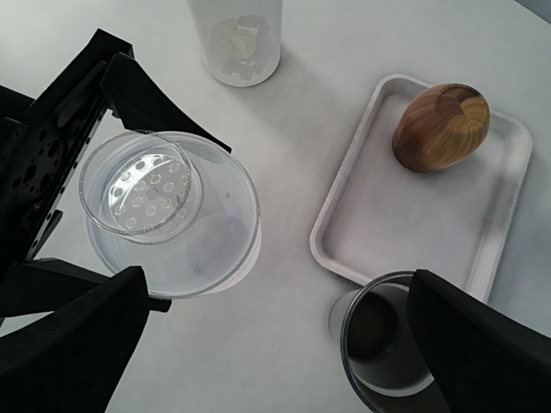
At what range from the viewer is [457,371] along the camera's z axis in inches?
3.59

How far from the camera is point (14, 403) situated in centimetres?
6.0

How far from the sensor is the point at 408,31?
1.313 feet

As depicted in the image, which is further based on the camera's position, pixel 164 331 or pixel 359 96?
pixel 359 96

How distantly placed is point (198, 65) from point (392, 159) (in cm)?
25.3

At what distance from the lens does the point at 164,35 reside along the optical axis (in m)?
0.392

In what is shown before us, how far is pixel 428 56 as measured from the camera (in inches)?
15.42

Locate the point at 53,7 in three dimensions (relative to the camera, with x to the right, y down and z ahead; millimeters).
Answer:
(-278, -249, 399)

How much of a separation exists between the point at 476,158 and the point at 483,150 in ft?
0.045

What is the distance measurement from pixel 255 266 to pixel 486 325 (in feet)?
0.845

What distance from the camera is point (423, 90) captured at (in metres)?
0.363

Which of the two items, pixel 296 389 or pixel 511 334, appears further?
pixel 296 389

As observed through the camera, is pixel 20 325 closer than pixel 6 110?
No

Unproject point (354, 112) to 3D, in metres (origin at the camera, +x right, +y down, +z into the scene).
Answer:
(0.092, -0.110, 0.371)

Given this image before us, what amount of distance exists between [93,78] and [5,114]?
4.2 centimetres

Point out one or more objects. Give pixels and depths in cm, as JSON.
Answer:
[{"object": "brown wooden cup", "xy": [460, 114], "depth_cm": 28.2}, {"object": "clear shaker cap", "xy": [205, 222], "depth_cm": 13.1}]

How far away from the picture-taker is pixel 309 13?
40.4 cm

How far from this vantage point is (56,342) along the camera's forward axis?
73mm
